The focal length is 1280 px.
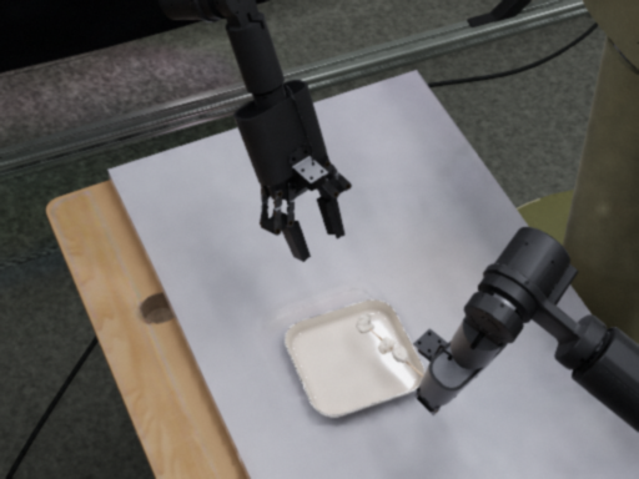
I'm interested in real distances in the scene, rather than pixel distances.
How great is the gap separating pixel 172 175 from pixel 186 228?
0.341 feet

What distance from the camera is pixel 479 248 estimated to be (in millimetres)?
1743

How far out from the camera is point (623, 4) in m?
1.367

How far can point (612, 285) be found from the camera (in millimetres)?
1713

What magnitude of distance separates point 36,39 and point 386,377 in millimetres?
1377

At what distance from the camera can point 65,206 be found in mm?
1832

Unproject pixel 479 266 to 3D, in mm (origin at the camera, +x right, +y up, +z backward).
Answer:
(217, -36, -1724)

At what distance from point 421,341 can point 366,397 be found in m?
0.179

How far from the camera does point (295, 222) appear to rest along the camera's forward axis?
5.131 feet

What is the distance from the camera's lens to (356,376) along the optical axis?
5.287 feet

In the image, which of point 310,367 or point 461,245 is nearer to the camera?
point 310,367

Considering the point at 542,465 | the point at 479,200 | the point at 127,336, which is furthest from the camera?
the point at 479,200

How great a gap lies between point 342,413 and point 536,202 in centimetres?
70.0

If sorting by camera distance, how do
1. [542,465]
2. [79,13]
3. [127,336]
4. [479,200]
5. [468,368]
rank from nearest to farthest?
[468,368], [542,465], [127,336], [479,200], [79,13]

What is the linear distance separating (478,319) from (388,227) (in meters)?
0.560

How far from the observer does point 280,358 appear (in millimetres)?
1634

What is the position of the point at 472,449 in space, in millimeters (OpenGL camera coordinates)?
(185, -255, -1547)

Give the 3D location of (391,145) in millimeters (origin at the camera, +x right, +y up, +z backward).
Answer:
(105, 138, -1868)

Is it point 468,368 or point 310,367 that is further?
point 310,367

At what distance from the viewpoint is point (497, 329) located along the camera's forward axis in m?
1.209

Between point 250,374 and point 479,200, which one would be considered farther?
point 479,200

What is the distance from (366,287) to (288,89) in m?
0.335

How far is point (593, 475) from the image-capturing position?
1522 mm
